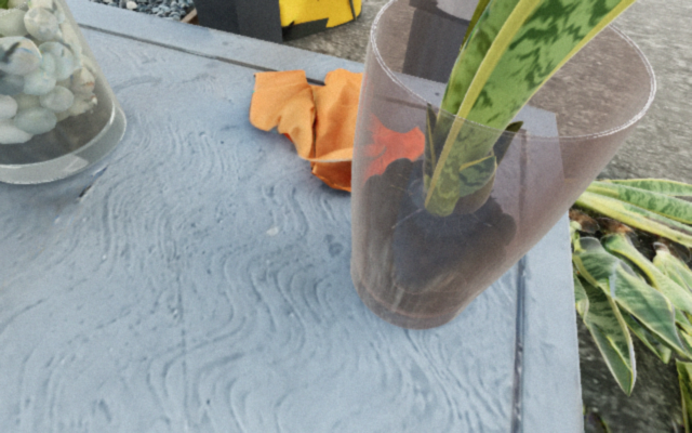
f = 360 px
more remote of the spot at pixel (112, 297) and the spot at pixel (493, 113): The spot at pixel (112, 297).
the spot at pixel (16, 224) or the spot at pixel (233, 427) farther away: The spot at pixel (16, 224).
camera-to-spot at pixel (518, 293) distance: 29 cm.
the spot at pixel (53, 230) distance to camera: 30 cm.
the spot at pixel (688, 112) z distance from camera: 100 cm.
straight-line distance the spot at pixel (16, 224) to the spot at pixel (688, 112): 144 cm.
